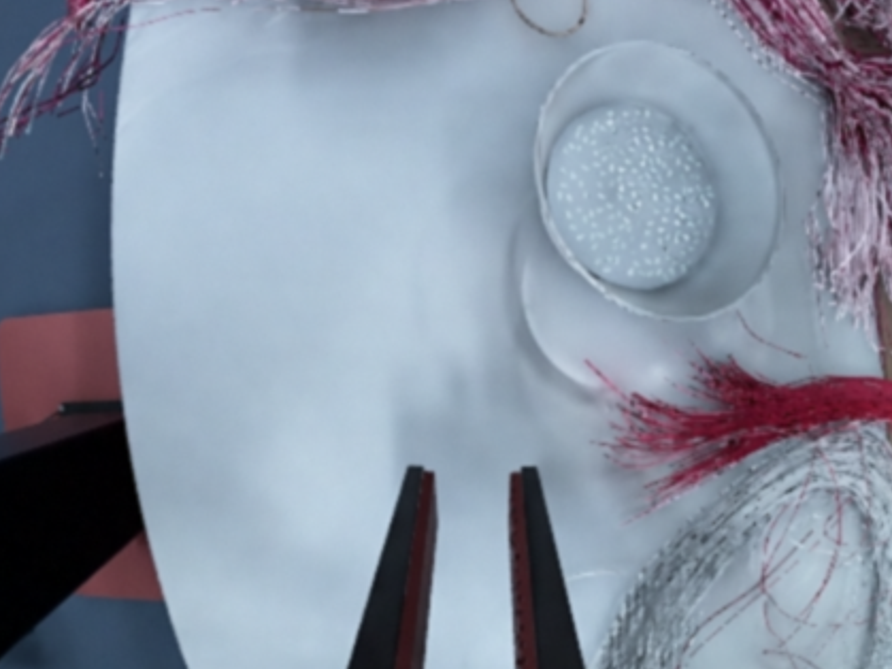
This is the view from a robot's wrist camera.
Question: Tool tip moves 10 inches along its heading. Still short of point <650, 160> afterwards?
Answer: no

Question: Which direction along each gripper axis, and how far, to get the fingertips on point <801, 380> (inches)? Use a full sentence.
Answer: Using the gripper's own axes, the move from the fingertips to point <801, 380> is 7.3 inches right, 1.3 inches down and 4.8 inches forward.

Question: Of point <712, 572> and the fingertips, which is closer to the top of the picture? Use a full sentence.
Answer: The fingertips are nearer the top of the picture than point <712, 572>.

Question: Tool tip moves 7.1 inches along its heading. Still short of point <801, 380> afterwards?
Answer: no

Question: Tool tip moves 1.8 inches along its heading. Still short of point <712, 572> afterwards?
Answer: yes

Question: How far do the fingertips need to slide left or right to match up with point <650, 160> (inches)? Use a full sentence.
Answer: I need to move sideways to line up with point <650, 160>, and the move is 3.3 inches right.

